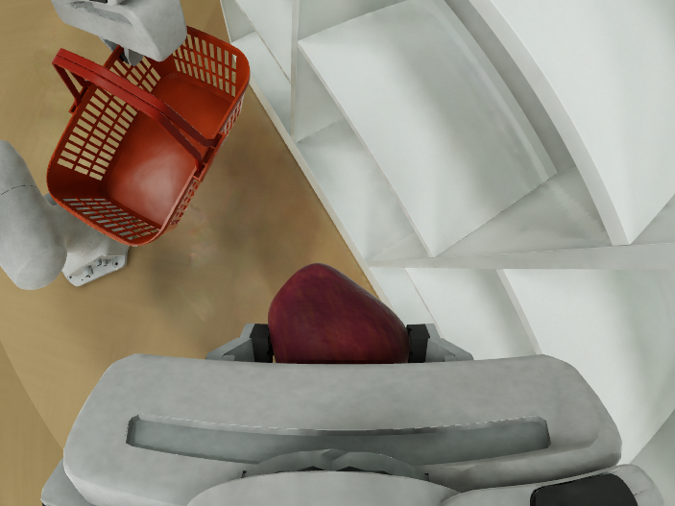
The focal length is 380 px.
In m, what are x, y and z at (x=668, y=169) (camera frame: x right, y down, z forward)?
(0.161, -0.041, 0.131)

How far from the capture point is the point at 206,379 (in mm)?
133

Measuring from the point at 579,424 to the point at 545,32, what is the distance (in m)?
0.154

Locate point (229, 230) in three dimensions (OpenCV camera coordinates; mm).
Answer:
(-231, -47, 779)

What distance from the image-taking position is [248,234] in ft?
2.571

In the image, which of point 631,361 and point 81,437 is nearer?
point 81,437

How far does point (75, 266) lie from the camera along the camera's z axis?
65.6cm

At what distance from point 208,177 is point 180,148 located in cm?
35.6

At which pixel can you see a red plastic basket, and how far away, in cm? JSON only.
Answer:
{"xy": [136, 184], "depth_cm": 42.5}

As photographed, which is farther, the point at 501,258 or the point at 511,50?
the point at 501,258

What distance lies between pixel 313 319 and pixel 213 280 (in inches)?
25.74

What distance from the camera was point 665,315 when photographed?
26.7cm

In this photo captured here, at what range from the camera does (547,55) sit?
12.3 centimetres

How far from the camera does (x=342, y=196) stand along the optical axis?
28.12 inches

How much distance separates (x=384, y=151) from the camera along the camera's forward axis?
14.17 inches

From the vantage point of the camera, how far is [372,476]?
0.218ft

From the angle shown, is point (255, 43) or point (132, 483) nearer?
point (132, 483)

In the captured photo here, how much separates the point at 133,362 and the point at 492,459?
0.142m
